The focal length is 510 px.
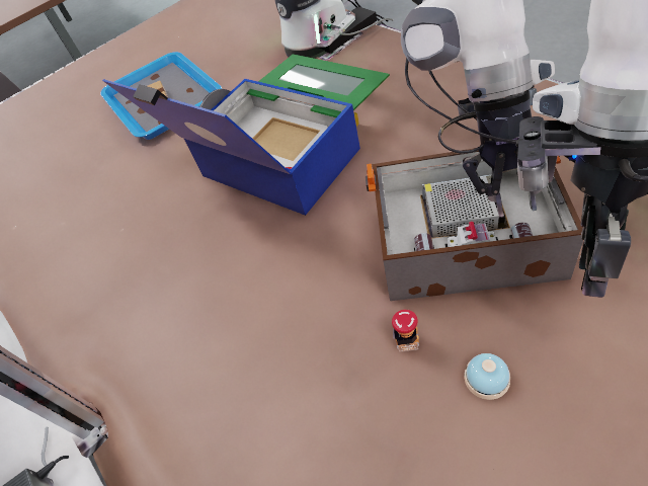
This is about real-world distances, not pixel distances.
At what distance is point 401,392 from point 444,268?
20.4 centimetres

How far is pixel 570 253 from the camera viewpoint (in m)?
0.787

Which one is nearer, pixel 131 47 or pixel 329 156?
pixel 329 156

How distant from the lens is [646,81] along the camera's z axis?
42.2 centimetres

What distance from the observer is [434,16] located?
698 mm

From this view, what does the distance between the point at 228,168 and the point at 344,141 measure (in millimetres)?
255

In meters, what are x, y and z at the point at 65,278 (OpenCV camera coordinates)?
(-0.543, 0.075, 1.067)

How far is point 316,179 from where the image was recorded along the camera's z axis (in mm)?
1036

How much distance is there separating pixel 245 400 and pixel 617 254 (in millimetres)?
578

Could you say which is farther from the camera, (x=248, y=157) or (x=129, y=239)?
(x=129, y=239)

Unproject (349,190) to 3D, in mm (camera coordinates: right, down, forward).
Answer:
(54, -110, 1070)

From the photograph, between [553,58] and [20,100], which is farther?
[553,58]

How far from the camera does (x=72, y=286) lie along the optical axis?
41.33 inches

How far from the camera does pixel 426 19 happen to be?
704 mm

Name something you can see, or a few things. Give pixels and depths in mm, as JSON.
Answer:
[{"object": "blue tray", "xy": [126, 79], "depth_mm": 1494}, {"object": "light-blue dome", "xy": [488, 370], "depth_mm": 727}, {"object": "blue box", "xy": [261, 156], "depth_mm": 913}]

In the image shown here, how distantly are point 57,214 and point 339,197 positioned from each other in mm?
682

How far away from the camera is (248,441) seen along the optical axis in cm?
77.4

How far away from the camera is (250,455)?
761 millimetres
